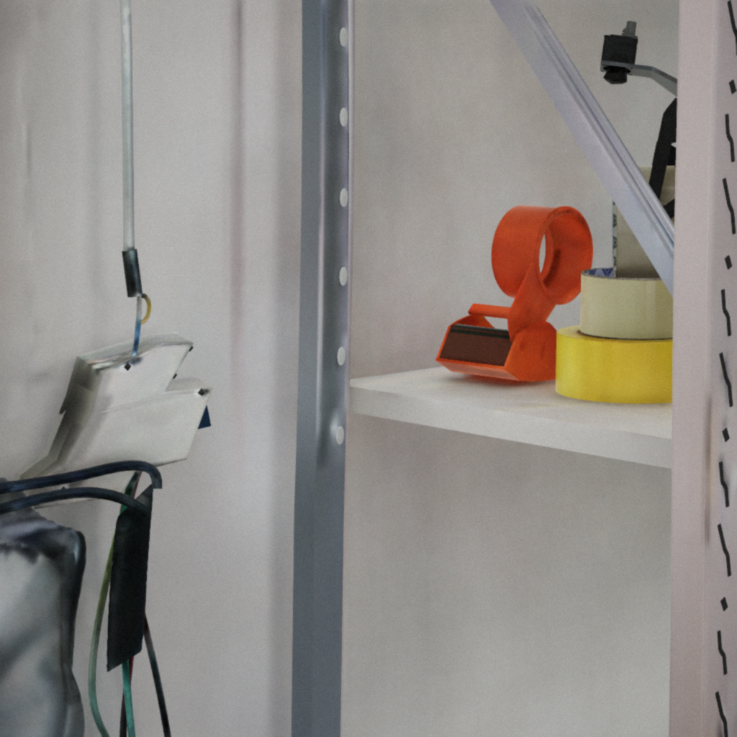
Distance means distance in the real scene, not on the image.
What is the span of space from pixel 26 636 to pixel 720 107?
572mm

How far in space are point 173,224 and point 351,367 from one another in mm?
221

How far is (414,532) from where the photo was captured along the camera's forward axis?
1944mm

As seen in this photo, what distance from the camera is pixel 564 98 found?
1574mm

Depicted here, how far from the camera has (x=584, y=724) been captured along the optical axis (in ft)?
6.99

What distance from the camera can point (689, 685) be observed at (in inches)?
60.07

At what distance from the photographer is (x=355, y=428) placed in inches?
74.12

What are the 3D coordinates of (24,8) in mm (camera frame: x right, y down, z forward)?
(-234, -245, 1612)

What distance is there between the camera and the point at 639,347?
1722mm

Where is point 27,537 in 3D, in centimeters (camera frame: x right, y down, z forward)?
(-22.9, 11.4, 159.0)

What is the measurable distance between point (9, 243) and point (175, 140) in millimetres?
163

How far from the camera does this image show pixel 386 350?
189.8 centimetres

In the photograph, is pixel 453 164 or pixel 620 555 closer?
pixel 453 164

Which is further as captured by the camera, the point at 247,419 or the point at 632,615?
the point at 632,615

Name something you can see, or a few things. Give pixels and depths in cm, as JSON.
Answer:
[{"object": "orange tape dispenser", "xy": [525, 352], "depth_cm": 180.7}, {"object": "yellow tape roll", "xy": [614, 381], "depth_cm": 172.8}]

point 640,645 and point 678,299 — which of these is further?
point 640,645

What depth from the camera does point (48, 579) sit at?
1.60 meters

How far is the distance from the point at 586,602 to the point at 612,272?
42.1 cm
